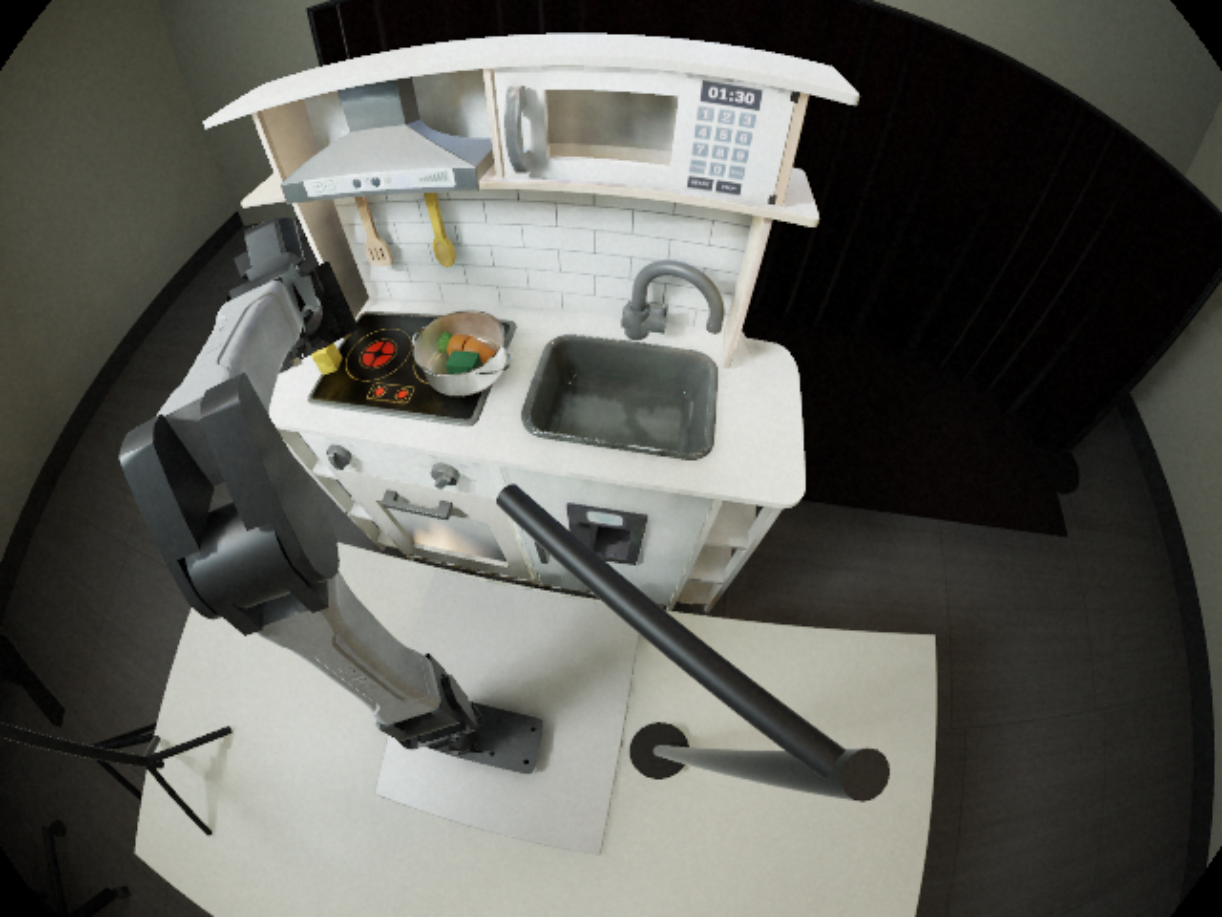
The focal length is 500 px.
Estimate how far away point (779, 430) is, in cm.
60.9
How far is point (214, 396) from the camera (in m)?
0.193
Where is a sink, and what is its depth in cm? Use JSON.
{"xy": [631, 396], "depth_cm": 71.0}
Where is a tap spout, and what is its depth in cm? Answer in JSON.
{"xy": [718, 316], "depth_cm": 59.0}
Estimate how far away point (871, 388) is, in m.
1.379
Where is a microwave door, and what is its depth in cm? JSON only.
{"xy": [667, 132], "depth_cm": 39.3}
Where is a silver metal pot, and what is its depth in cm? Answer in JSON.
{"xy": [424, 350], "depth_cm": 63.2}
